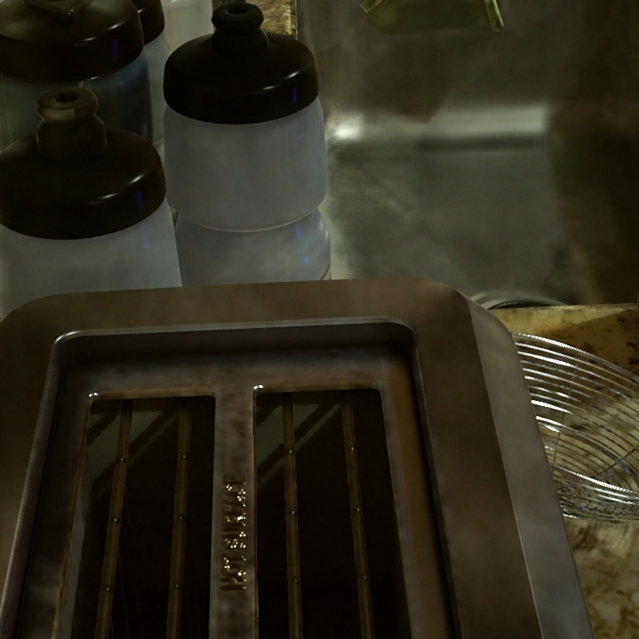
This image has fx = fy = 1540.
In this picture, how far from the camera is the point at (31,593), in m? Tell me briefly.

Approximately 0.42 m.

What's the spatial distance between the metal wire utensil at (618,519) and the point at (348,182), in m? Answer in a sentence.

That's roughly 0.94 m.

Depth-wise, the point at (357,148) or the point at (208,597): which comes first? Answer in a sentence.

The closer one is the point at (208,597).

